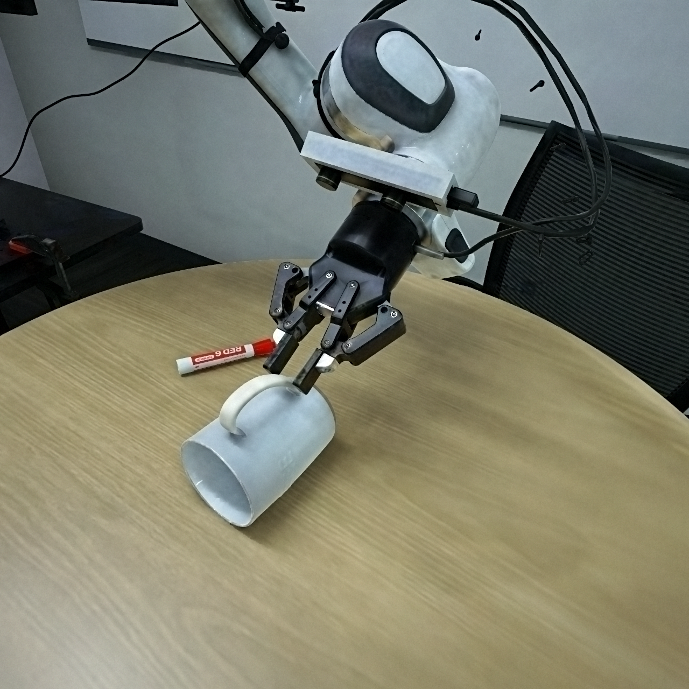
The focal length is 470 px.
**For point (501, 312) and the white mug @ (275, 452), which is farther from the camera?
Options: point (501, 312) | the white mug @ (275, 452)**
point (501, 312)

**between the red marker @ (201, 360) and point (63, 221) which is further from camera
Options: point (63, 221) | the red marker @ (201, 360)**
point (63, 221)

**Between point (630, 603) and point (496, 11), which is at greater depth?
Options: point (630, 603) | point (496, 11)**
point (496, 11)

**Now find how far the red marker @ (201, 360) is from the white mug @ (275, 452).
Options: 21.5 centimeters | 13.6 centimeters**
21.5 centimeters

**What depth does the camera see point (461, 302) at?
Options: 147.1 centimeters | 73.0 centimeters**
73.0 centimeters

